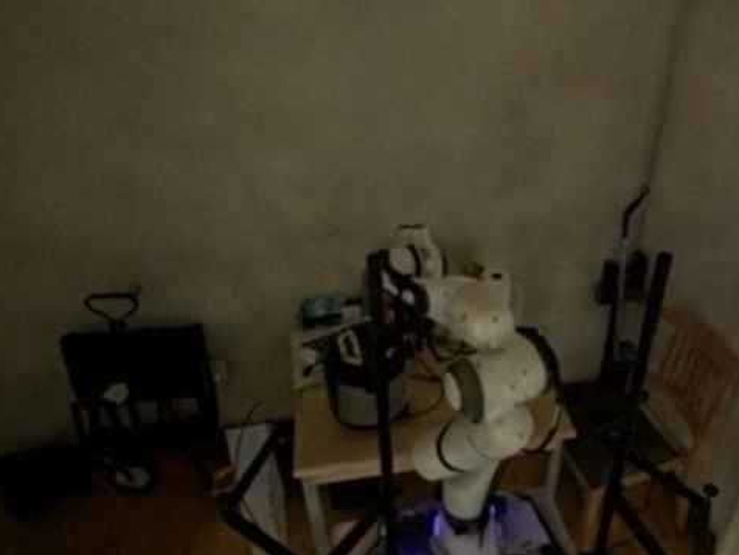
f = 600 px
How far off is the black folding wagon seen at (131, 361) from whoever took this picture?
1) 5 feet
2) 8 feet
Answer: 2) 8 feet
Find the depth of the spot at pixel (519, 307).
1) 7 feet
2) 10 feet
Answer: 1) 7 feet
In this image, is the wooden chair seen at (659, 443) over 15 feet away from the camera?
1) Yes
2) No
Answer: 2) No
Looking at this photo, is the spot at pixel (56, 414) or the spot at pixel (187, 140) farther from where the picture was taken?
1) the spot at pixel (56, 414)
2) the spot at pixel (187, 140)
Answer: 1) the spot at pixel (56, 414)
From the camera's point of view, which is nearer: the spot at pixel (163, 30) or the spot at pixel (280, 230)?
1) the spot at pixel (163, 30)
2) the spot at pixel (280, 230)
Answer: 1) the spot at pixel (163, 30)
